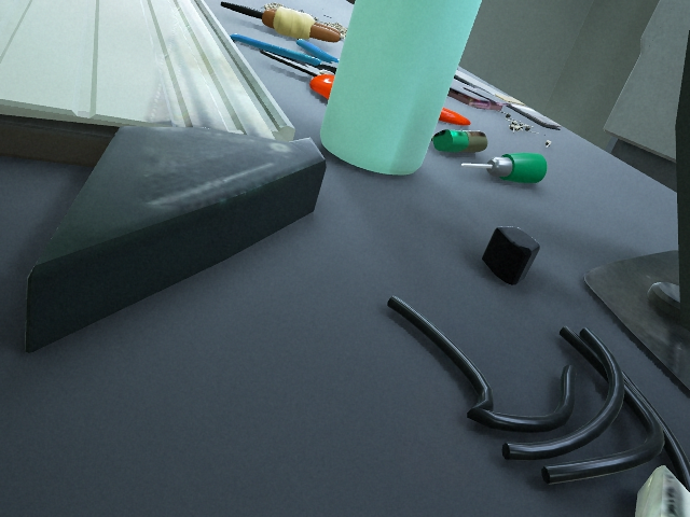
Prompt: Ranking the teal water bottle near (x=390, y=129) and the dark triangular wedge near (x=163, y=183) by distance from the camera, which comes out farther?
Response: The teal water bottle.

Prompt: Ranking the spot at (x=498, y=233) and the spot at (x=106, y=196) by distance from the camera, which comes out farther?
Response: The spot at (x=498, y=233).

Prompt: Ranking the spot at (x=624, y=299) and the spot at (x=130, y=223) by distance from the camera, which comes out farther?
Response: The spot at (x=624, y=299).

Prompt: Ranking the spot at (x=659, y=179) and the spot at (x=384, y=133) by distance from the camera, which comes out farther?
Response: The spot at (x=659, y=179).

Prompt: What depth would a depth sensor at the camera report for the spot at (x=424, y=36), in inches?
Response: 10.7in.

